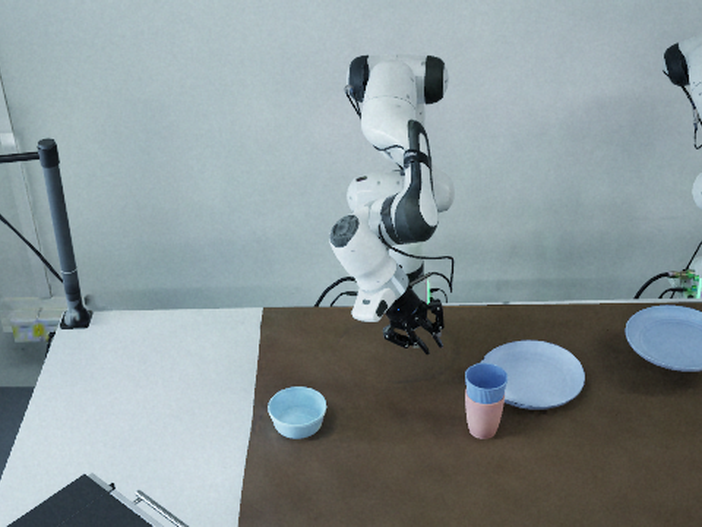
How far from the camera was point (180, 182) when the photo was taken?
3.11 m

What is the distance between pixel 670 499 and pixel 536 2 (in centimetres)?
135.1

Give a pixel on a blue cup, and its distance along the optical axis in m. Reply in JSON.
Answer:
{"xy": [487, 381], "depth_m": 2.208}

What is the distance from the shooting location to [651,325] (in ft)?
7.90

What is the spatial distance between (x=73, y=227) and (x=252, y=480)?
135.3cm

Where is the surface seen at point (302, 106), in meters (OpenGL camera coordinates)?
(-0.135, 0.432, -2.981)

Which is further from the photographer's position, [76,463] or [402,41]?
[402,41]

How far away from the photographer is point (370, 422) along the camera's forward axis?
7.420 feet

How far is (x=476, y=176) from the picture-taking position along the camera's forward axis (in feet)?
10.18

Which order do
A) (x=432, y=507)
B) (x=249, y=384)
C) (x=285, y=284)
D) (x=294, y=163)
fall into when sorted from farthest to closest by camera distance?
(x=285, y=284) > (x=294, y=163) > (x=249, y=384) > (x=432, y=507)

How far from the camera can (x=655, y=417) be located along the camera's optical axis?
226.3 cm

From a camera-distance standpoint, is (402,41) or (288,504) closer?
(288,504)

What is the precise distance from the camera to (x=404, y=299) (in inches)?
83.87

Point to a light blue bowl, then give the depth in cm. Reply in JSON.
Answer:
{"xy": [306, 419], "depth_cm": 226.5}

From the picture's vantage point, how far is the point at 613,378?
237.0 centimetres

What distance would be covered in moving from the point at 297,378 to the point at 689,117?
54.10 inches

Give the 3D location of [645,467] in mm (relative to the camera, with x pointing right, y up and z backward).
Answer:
(574, -398, -2144)

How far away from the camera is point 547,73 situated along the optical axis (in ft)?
9.62

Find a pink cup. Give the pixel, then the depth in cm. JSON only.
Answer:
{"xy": [484, 423], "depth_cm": 218.0}

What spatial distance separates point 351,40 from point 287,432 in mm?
1157
